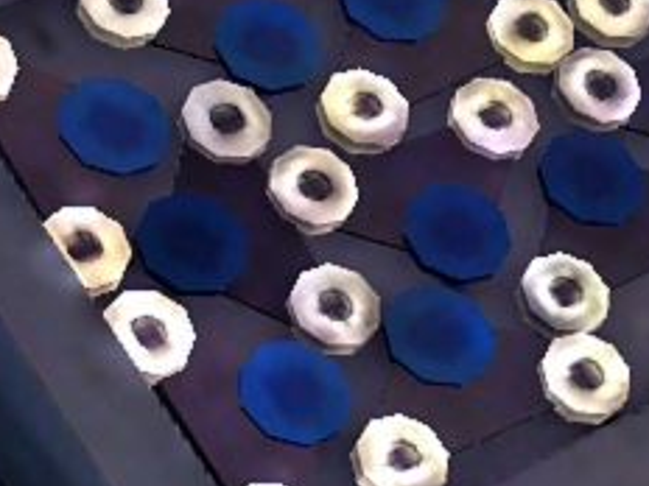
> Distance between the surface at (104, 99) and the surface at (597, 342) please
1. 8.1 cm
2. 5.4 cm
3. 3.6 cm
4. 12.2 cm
1. 8.1 cm
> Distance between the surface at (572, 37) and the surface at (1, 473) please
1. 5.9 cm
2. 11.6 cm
2. 11.6 cm
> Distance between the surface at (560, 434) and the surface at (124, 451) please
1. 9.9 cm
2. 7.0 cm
2. 7.0 cm
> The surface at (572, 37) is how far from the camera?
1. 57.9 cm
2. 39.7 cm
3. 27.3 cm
1. 57.9 cm
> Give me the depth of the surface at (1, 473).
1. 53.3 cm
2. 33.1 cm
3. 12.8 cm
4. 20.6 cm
1. 53.3 cm
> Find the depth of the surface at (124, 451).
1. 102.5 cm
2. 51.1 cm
2. 51.1 cm
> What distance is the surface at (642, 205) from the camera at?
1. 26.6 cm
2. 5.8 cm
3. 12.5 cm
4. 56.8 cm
4. 56.8 cm
